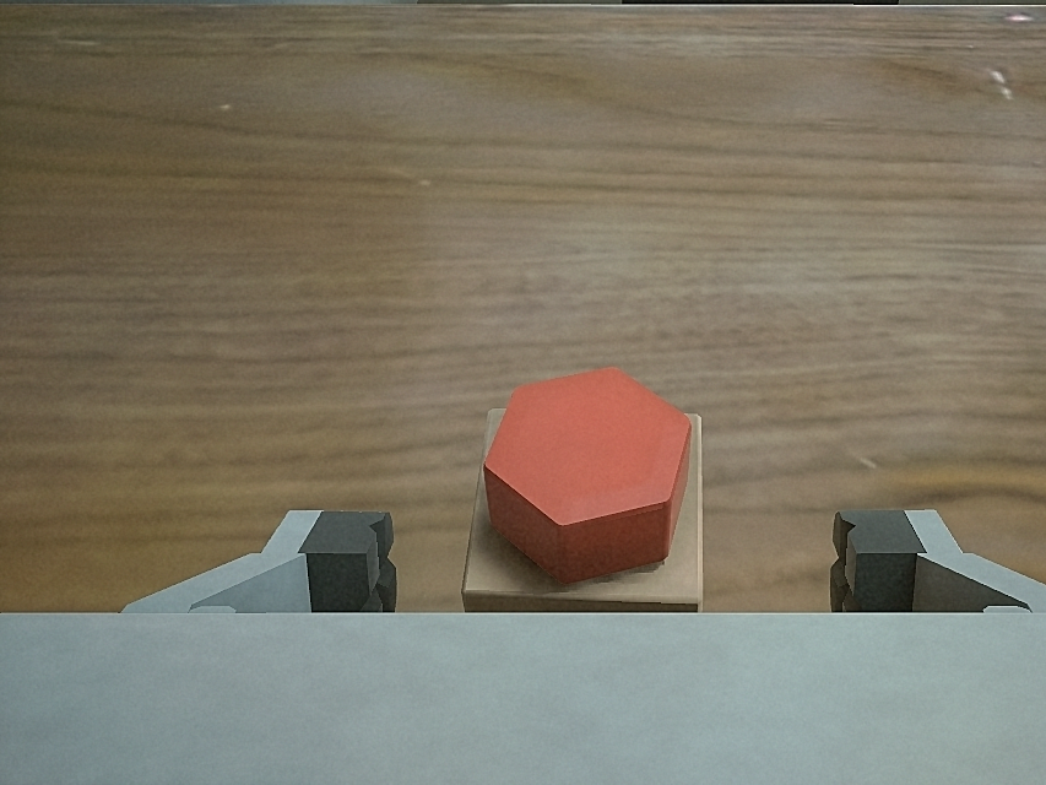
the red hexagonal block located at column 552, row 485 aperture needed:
2.5 cm
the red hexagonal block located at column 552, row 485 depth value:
13.7 cm
